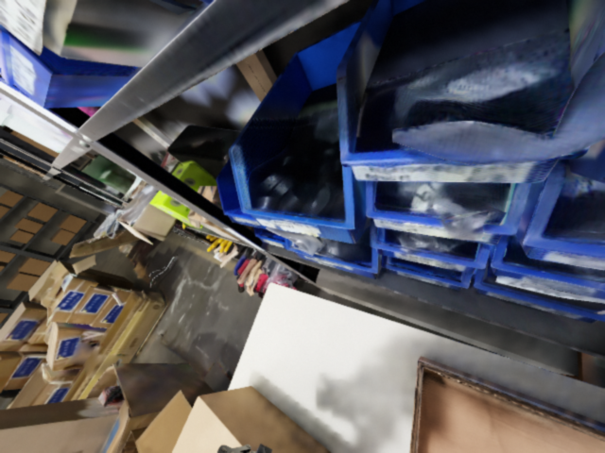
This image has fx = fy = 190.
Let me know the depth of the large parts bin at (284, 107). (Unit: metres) About 0.393 m.
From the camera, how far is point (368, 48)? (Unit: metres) About 0.167 m.
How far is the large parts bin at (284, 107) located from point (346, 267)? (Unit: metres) About 0.357 m.
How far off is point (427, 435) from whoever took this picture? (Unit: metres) About 0.276 m.
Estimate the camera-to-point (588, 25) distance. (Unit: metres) About 0.091 m.
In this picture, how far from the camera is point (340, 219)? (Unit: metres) About 0.252 m.
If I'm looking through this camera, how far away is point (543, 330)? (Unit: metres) About 0.294 m.
